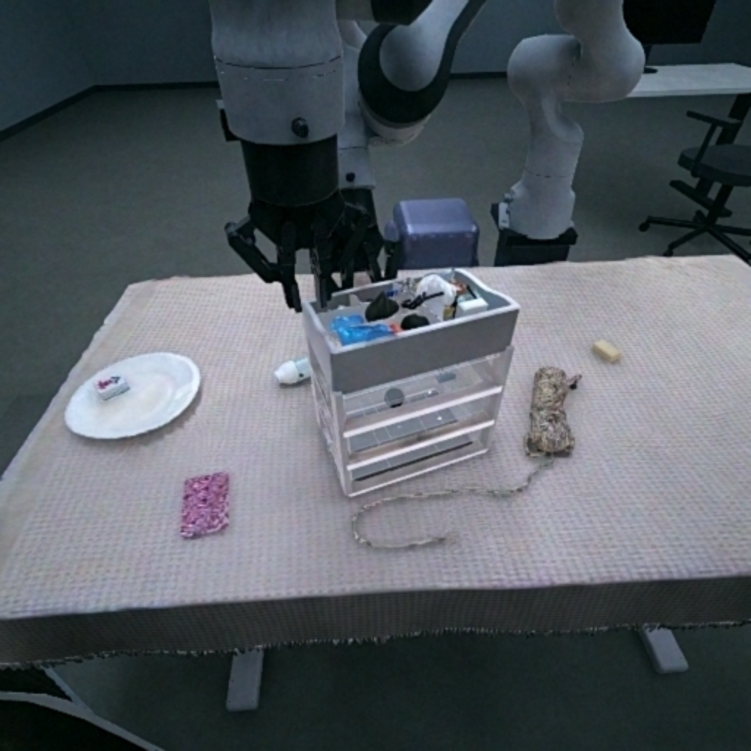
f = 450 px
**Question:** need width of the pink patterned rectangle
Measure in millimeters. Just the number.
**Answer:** 60

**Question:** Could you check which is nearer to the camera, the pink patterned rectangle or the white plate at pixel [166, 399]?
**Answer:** pink patterned rectangle

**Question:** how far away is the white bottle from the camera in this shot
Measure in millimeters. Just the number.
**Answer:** 724

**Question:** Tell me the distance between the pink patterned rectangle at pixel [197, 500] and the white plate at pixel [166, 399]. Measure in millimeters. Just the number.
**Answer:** 213

